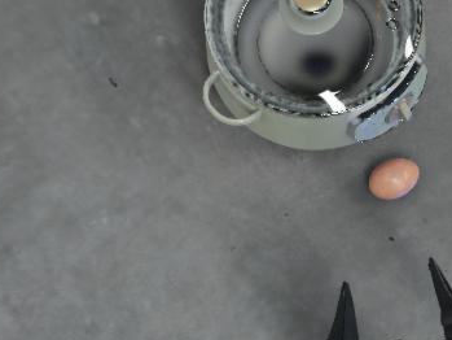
How wide must the gripper open to fit around the brown egg? about 0.2 feet
Need depth of the green pot from the camera. about 6.2 feet
